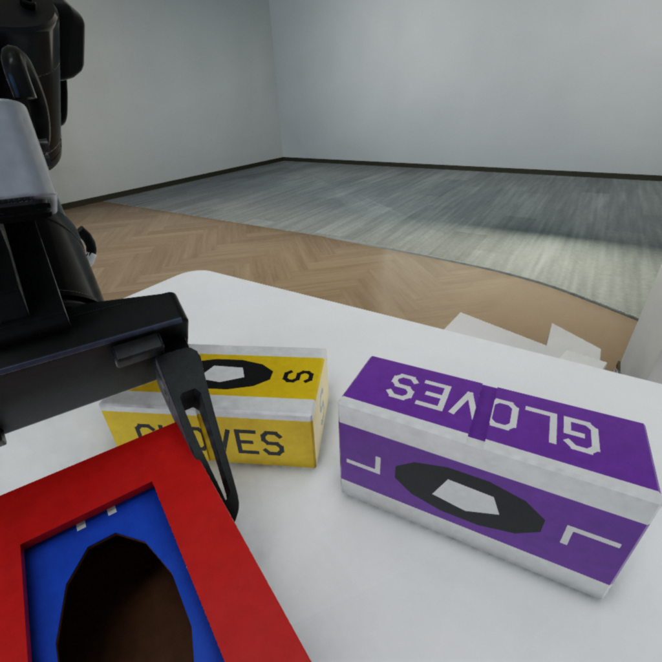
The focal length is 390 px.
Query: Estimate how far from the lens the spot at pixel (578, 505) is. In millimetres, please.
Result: 154 millimeters
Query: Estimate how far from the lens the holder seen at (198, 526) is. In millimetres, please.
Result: 129 millimeters
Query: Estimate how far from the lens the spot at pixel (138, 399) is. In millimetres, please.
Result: 233 millimeters
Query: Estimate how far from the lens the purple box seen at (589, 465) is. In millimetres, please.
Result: 152 millimeters
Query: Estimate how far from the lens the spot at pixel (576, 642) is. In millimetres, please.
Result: 160 millimeters
